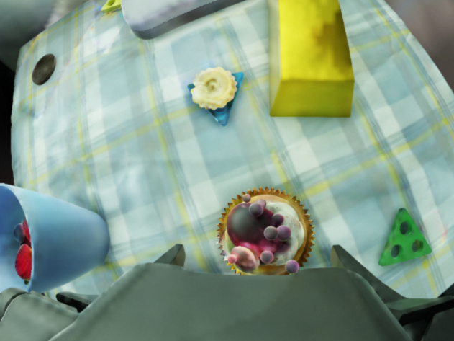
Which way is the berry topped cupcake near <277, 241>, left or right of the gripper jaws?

right

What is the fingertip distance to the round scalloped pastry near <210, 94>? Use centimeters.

13.5 cm

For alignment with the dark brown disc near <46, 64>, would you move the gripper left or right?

left

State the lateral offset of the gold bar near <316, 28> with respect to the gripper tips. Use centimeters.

right by 4.8 cm

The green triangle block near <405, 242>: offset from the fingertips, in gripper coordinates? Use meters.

right by 0.125 m, down by 0.036 m, forward by 0.039 m

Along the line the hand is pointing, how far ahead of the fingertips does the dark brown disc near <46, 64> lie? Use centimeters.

15.4 cm

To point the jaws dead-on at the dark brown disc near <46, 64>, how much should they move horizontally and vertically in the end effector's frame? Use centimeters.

left by 28.0 cm, up by 12.0 cm

